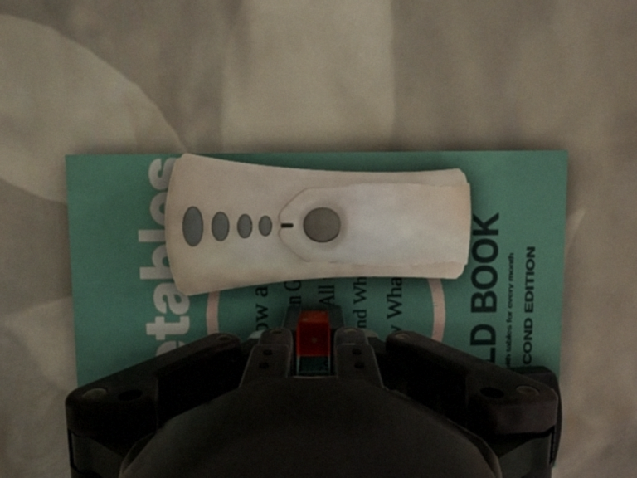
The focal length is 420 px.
So which is further, the surface at x=528, y=245 or the white remote at pixel x=334, y=234?
the surface at x=528, y=245
Which is closer to the camera if you compare the surface at x=42, y=353 and the surface at x=140, y=156?
the surface at x=140, y=156
Please determine how far apart the surface at x=629, y=265 and the white remote at pixel x=334, y=234 are.
approx. 0.177 m
